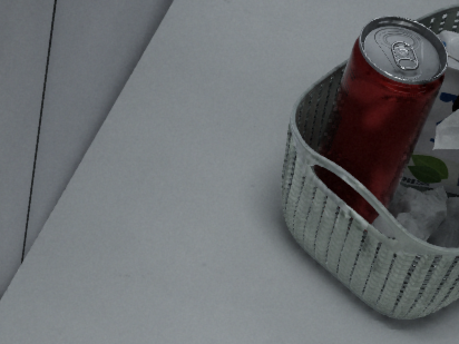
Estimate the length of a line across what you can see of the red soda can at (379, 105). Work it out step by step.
Physical span ~ 5.5 cm
Opposite edges: (338, 88), (424, 125)
Span in pixels = sqrt((424 - 338)**2 + (125 - 88)**2) = 94 px
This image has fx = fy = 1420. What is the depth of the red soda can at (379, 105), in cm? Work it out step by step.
Depth = focal length * physical span / span in pixels = 1420 * 5.5 / 94 = 83.1 cm
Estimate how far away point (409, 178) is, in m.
0.966
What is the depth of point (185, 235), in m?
0.892
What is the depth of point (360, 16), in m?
1.065
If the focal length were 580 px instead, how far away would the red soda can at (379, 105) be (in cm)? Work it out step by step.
Depth = focal length * physical span / span in pixels = 580 * 5.5 / 94 = 33.9 cm
